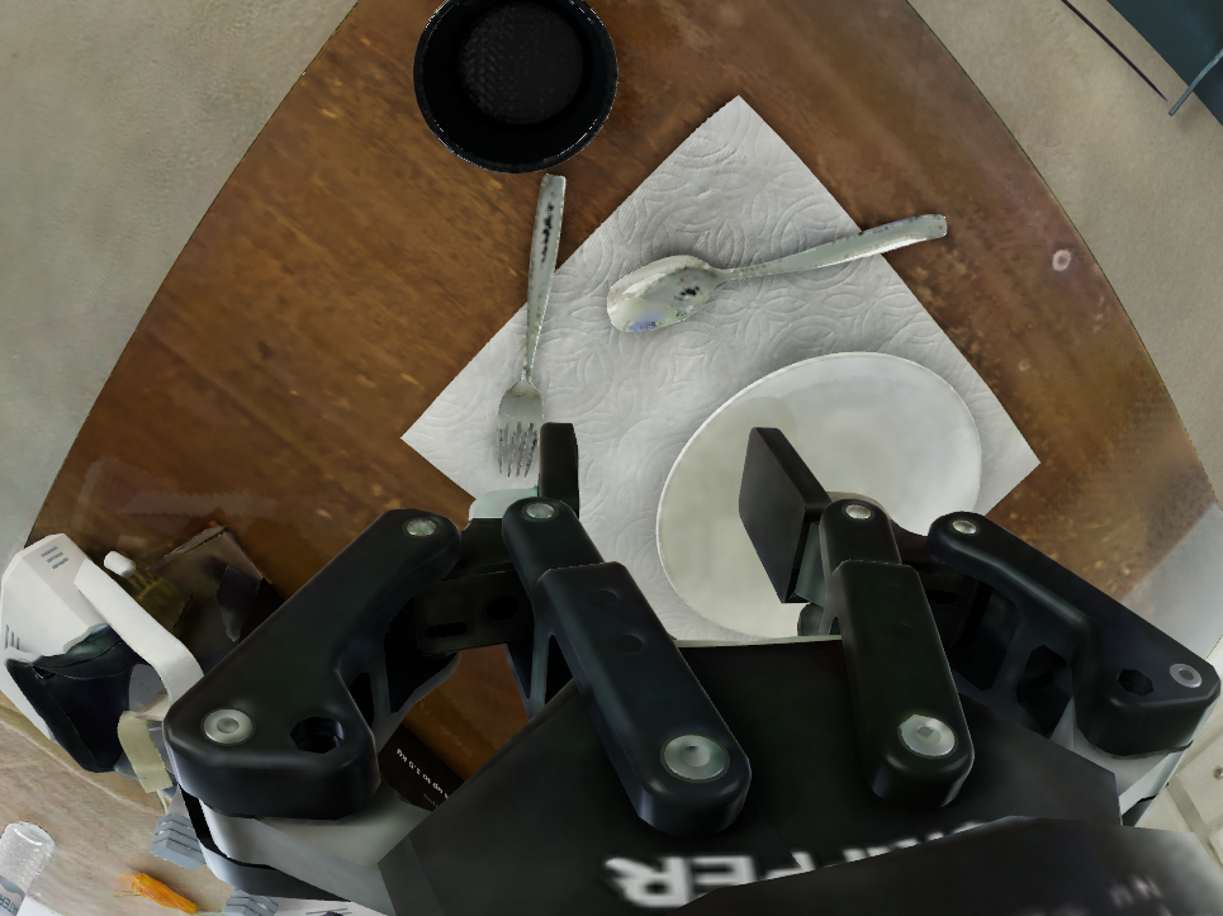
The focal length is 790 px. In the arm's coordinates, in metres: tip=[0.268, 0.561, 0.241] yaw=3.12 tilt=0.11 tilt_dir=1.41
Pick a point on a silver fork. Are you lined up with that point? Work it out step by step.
Silver fork: at (550, 202)
Spot straight below the gripper: (591, 191)
Error right in the picture ≈ -0.022 m
Error up in the picture ≈ -0.006 m
Picture right, in the arm's axes = (cos(yaw), sin(yaw)) = (cos(3.12), sin(3.12)) = (-1.000, 0.022)
Picture up, in the arm's axes = (-sin(yaw), cos(yaw)) = (-0.022, -1.000)
Move = error right * picture right + error up * picture up = -0.022 * (-1.000, 0.022) + (-0.006) * (-0.022, -1.000) = (0.022, 0.006) m
Target = tip + move = (0.268, 0.561) + (0.022, 0.006) = (0.290, 0.567) m
Length of the move = sqrt(0.022^2 + 0.006^2) = 0.023 m
Lined up (within 0.02 m)? 0.023 >= 0.02, so no
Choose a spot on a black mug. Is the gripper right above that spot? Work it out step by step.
Black mug: at (482, 86)
Spot straight below the gripper: (591, 191)
Error right in the picture ≈ -0.059 m
Error up in the picture ≈ 0.055 m
Picture right, in the arm's axes = (cos(yaw), sin(yaw)) = (cos(3.12), sin(3.12)) = (-1.000, 0.022)
Picture up, in the arm's axes = (-sin(yaw), cos(yaw)) = (-0.022, -1.000)
Move = error right * picture right + error up * picture up = -0.059 * (-1.000, 0.022) + 0.055 * (-0.022, -1.000) = (0.058, -0.056) m
Target = tip + move = (0.268, 0.561) + (0.058, -0.056) = (0.326, 0.505) m
Length of the move = sqrt(0.058^2 + (-0.056)^2) = 0.081 m
Lined up (within 0.02 m)? 0.081 >= 0.02, so no
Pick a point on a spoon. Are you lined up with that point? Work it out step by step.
Spoon: at (629, 300)
Spot straight below the gripper: (591, 191)
Error right in the picture ≈ 0.024 m
Error up in the picture ≈ -0.057 m
Picture right, in the arm's axes = (cos(yaw), sin(yaw)) = (cos(3.12), sin(3.12)) = (-1.000, 0.022)
Picture up, in the arm's axes = (-sin(yaw), cos(yaw)) = (-0.022, -1.000)
Move = error right * picture right + error up * picture up = 0.024 * (-1.000, 0.022) + (-0.057) * (-0.022, -1.000) = (-0.023, 0.058) m
Target = tip + move = (0.268, 0.561) + (-0.023, 0.058) = (0.245, 0.619) m
Length of the move = sqrt((-0.023)^2 + 0.058^2) = 0.062 m
Lined up (within 0.02 m)? 0.062 >= 0.02, so no
